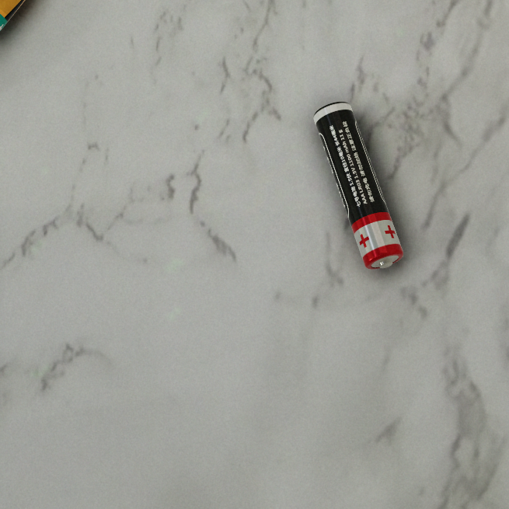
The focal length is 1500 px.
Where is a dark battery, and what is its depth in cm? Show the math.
Location: (353, 172)
Opposite edges: (328, 104), (387, 267)
Size in pixels = sqrt((387 - 328)^2 + (267 - 104)^2) = 173 px
Actual size ≈ 4.5 cm
Distance from the camera = focal length * actual size / size in pixels = 1500 * 4.5 / 173 = 39.0 cm
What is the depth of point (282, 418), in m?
0.372
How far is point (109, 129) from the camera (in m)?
0.402
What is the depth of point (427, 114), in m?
0.390
